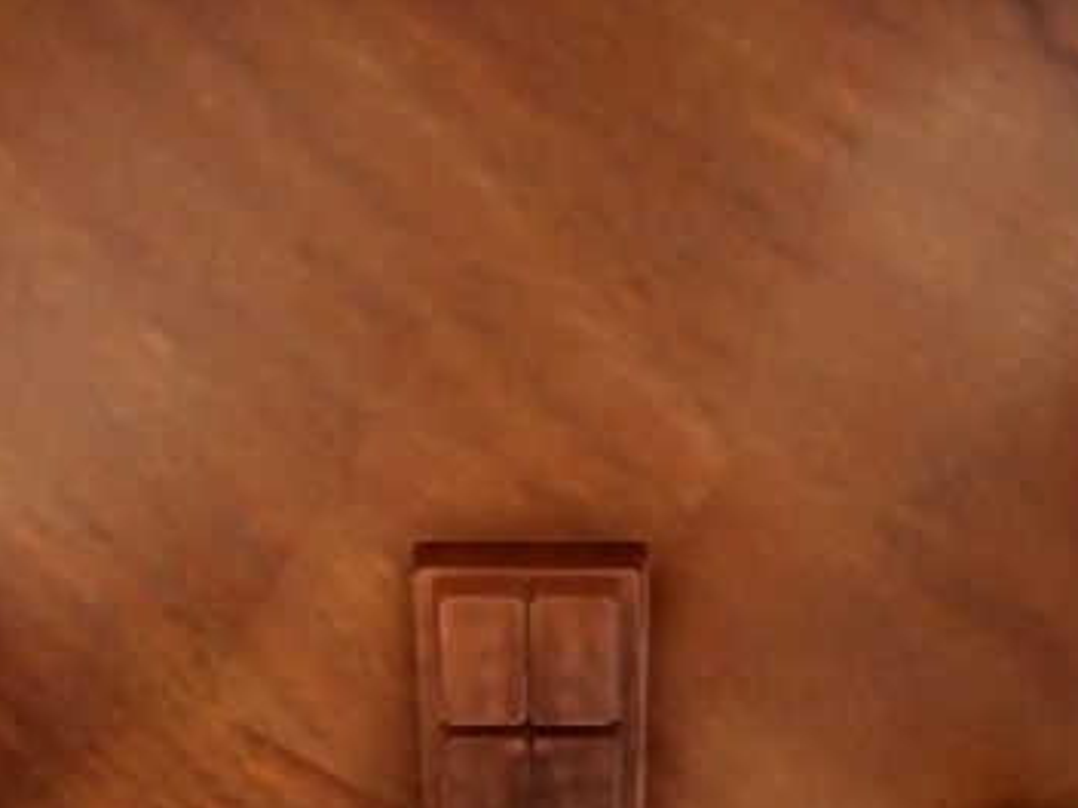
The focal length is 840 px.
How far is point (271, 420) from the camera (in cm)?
11.2
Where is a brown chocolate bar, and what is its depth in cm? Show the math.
Location: (558, 729)
Edge pixels: (423, 757), (645, 757)
Size in pixels = 645 - 423 = 222 px
Real size ~ 3.1 cm
Depth = focal length * real size / size in pixels = 840 * 3.1 / 222 = 11.7 cm
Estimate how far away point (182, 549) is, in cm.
11.7
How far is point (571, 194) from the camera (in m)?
0.104
